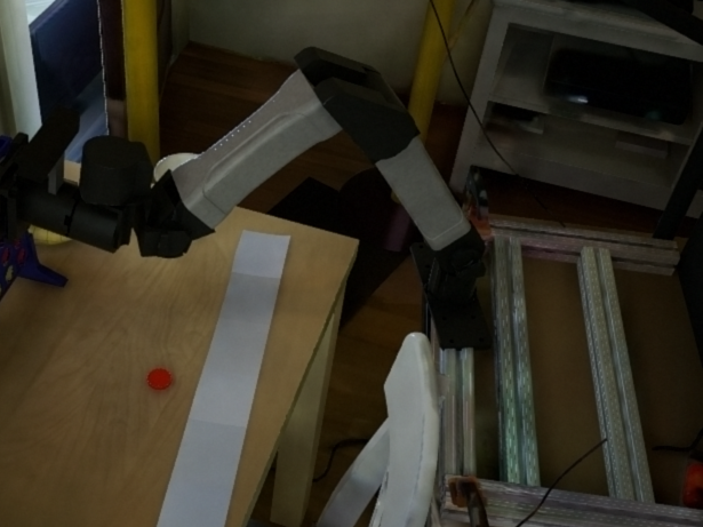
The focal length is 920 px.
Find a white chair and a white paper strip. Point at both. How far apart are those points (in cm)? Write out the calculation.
White chair: pixel (413, 394), depth: about 99.7 cm
White paper strip: pixel (192, 519), depth: about 104.0 cm
Offset across the image: about 28.3 cm
Depth offset = 104.0 - 99.7 = 4.3 cm
Straight-line distance = sqrt(offset across the image^2 + depth offset^2) = sqrt(28.3^2 + 4.3^2) = 28.6 cm
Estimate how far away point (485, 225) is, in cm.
136.9
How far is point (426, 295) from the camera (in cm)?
126.2
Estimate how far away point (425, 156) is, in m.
1.040
